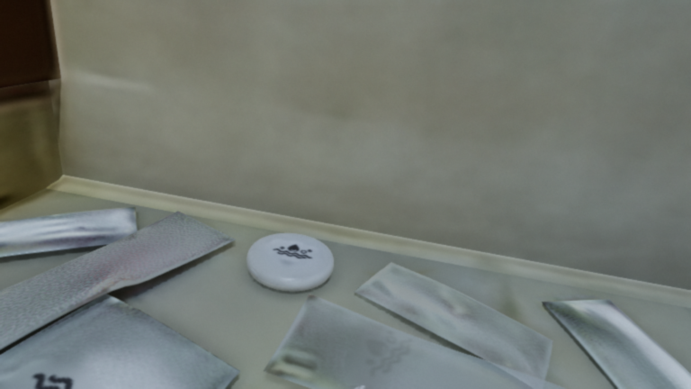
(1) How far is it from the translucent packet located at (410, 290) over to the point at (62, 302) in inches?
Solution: 5.5
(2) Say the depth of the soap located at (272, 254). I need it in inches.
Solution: 7.7
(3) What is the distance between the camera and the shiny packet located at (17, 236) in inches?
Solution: 7.1
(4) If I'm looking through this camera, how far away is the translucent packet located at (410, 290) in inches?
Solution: 7.4
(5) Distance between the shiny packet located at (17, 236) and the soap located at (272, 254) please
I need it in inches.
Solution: 4.5
